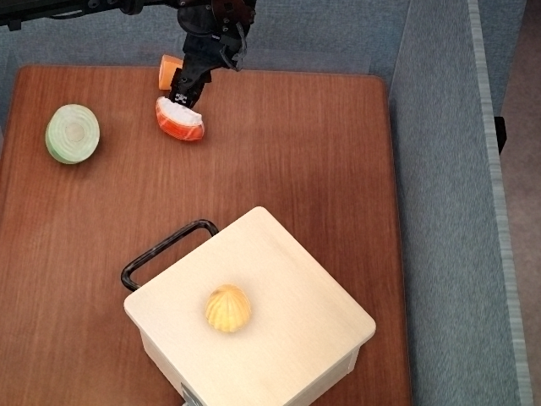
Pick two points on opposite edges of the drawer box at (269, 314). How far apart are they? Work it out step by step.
Physical size ~ 16.3 cm
Edges: (171, 383), (328, 273)
Apparent size = sqrt((328 - 171)**2 + (383 - 273)**2) = 192 px
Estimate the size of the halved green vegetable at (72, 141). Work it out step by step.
Physical size ~ 6.1 cm
Edges: (72, 104), (72, 163)
Apparent size = 163 - 104 = 59 px
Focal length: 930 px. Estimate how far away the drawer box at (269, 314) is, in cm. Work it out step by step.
Distance = focal length * physical size / apparent size = 930 * 16.3 / 192 = 79.0 cm
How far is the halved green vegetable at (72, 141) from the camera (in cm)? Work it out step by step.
Distance = focal length * physical size / apparent size = 930 * 6.1 / 59 = 96.2 cm
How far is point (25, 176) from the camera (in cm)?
92.5
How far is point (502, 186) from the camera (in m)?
0.603
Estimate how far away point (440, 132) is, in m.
0.767
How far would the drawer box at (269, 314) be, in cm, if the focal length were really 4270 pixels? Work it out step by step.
Distance = focal length * physical size / apparent size = 4270 * 16.3 / 192 = 362.5 cm
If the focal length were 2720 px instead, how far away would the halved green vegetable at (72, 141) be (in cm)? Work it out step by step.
Distance = focal length * physical size / apparent size = 2720 * 6.1 / 59 = 281.2 cm
